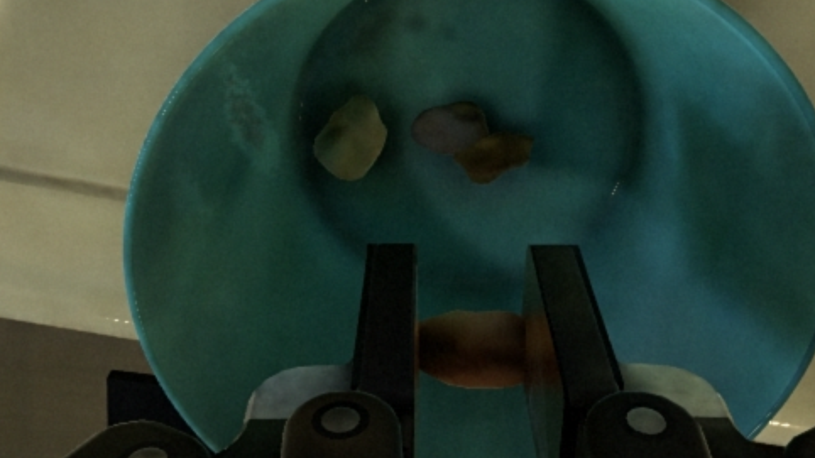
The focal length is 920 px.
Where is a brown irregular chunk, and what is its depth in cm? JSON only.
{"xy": [497, 149], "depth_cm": 17.2}
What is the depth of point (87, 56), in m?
0.177
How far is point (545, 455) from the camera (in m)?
0.117
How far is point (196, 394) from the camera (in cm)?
13.9
